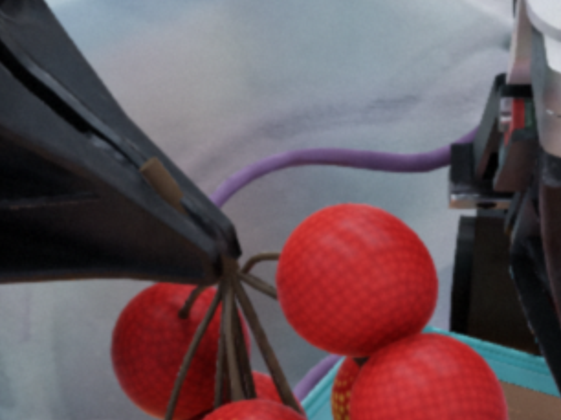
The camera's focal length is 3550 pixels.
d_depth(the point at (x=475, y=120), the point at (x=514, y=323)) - 1 ft
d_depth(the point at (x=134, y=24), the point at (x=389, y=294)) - 3 ft
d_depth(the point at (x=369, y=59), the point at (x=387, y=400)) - 3 ft
